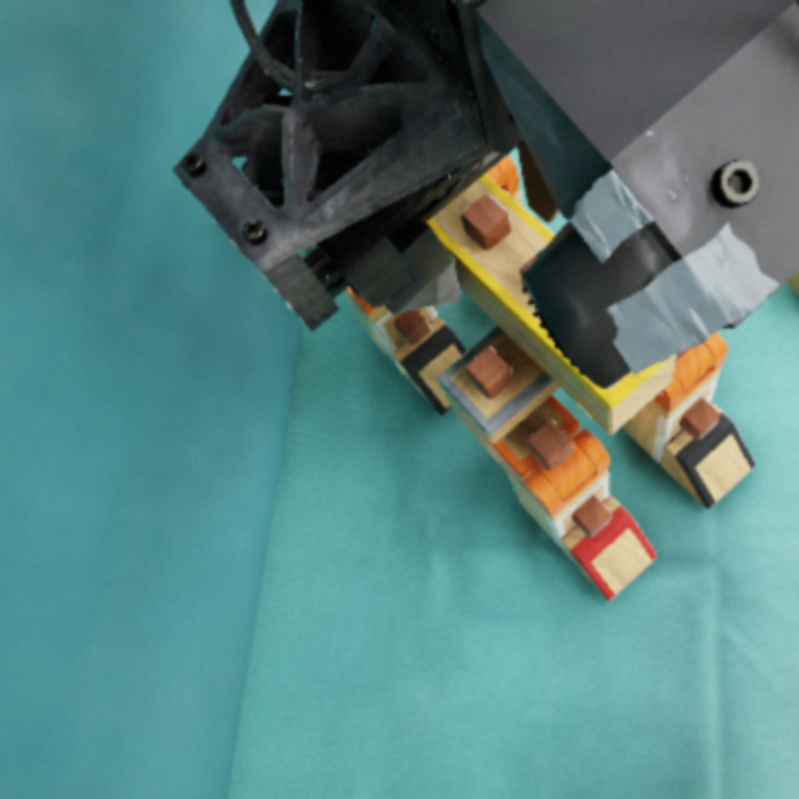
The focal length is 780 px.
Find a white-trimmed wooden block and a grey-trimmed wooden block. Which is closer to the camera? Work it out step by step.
White-trimmed wooden block: at (649, 440), depth ≈ 37.1 cm
Grey-trimmed wooden block: at (491, 376), depth ≈ 28.5 cm
Compare the depths: 28.5 < 37.1
Closer: grey-trimmed wooden block
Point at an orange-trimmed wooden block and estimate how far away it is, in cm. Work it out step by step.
Pixel: (540, 440)
Edge pixels: (499, 464), (563, 406)
Size in pixels = sqrt((563 - 499)^2 + (464 - 406)^2) = 86 px
True size ≈ 3.5 cm
Distance = focal length * true size / size in pixels = 780 * 3.5 / 86 = 31.7 cm
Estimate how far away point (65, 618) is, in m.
0.306
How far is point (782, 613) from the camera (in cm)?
35.4
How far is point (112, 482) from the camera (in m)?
0.331
